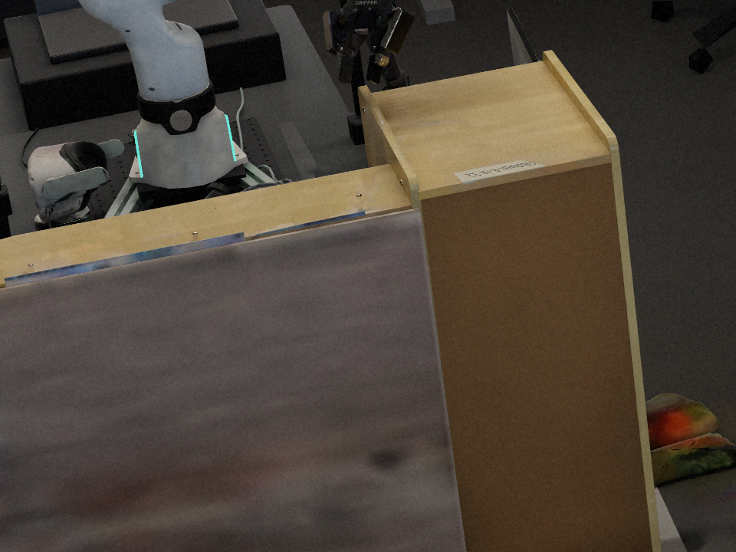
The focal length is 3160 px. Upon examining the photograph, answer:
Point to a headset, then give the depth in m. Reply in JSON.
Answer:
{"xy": [56, 179], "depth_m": 4.744}

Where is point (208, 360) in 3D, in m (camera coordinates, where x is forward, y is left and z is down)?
(4.158, 0.209, 0.112)

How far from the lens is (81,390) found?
4142 mm

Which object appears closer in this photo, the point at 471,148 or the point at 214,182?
the point at 471,148

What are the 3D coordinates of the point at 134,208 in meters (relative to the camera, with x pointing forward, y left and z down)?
(4.863, 0.360, -0.103)

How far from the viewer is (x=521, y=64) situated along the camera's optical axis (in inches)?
177.16

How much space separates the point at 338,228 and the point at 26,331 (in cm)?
42.7

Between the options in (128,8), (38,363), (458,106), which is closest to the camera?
(38,363)

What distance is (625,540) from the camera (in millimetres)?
4389

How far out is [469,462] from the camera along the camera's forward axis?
429.8 centimetres

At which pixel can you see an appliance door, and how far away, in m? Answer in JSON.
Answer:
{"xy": [524, 56], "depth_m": 4.611}

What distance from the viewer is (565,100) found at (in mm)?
4352

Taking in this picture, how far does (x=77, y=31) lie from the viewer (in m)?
5.503

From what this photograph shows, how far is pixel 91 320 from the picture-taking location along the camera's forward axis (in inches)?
161.66

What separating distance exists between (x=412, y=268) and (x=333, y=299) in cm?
11.2

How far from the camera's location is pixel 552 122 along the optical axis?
428.3 cm

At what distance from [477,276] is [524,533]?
0.396 meters

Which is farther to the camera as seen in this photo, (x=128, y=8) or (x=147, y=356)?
(x=128, y=8)

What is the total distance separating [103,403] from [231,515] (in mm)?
247
